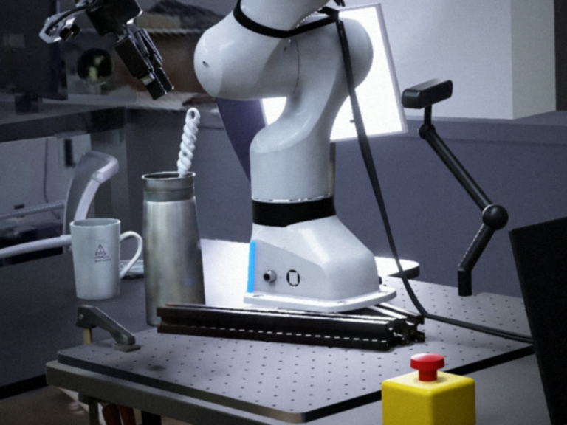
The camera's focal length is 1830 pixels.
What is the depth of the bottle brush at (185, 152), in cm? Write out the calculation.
True span ≈ 10.9 cm
Edges: (181, 177), (194, 107)
Span in pixels = √((194 - 181)² + (177 - 107)²) = 71 px
Depth = focal length · true span / span in pixels = 1830 · 10.9 / 71 = 280.9 cm
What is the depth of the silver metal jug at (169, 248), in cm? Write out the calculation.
True span ≈ 9.1 cm
Edges: (142, 250), (201, 247)
Span in pixels = √((201 - 142)² + (250 - 247)²) = 59 px
Depth = focal length · true span / span in pixels = 1830 · 9.1 / 59 = 282.3 cm
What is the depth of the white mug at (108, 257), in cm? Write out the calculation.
True span ≈ 13.9 cm
Edges: (104, 218), (112, 297)
Span in pixels = √((112 - 104)² + (297 - 218)²) = 79 px
Depth = focal length · true span / span in pixels = 1830 · 13.9 / 79 = 322.0 cm
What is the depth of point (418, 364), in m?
2.102
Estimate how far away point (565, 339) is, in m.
2.090
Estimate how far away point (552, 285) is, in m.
2.091
